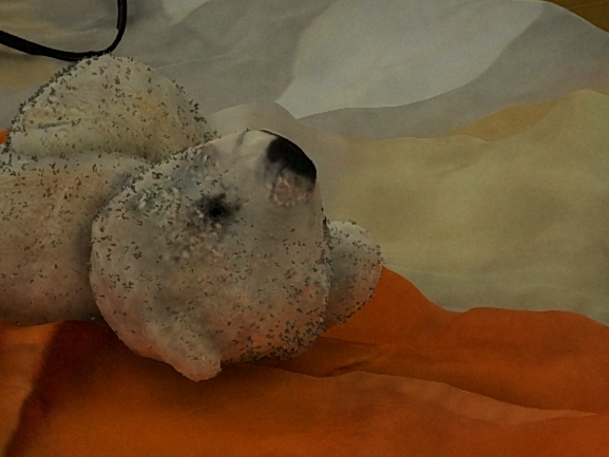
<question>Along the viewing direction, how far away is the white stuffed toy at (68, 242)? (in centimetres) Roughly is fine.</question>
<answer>82 cm</answer>
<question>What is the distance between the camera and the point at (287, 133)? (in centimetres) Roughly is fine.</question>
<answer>108 cm</answer>
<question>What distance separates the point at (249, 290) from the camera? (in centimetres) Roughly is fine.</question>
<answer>79 cm</answer>
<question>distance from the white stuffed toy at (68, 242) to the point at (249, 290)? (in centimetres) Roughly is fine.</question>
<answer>6 cm</answer>
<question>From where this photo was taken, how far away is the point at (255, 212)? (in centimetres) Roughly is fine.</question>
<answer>79 cm</answer>
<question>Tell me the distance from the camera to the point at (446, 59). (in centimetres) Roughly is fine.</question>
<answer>120 cm</answer>
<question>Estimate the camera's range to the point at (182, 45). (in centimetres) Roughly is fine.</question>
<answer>124 cm</answer>
